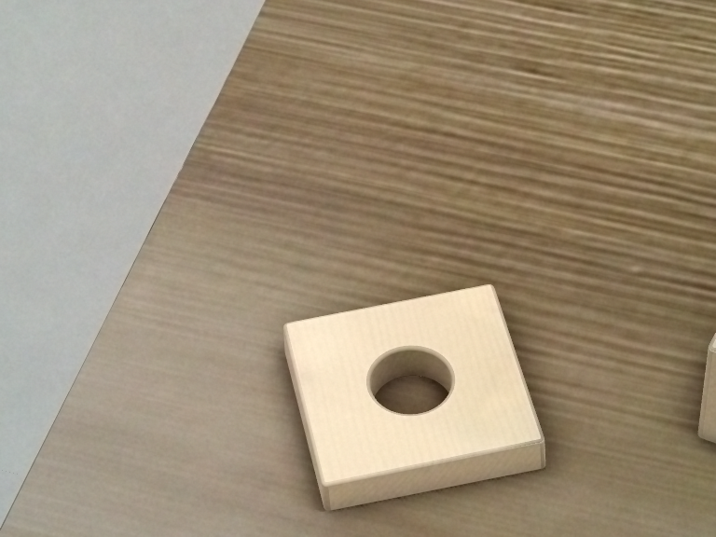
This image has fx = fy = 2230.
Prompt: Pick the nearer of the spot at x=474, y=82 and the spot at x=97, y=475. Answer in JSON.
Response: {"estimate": "spot at x=97, y=475"}

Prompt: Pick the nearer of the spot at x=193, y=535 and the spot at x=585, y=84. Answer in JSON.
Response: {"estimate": "spot at x=193, y=535"}

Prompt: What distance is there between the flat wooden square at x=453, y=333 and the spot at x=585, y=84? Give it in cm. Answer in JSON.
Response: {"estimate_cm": 8.9}

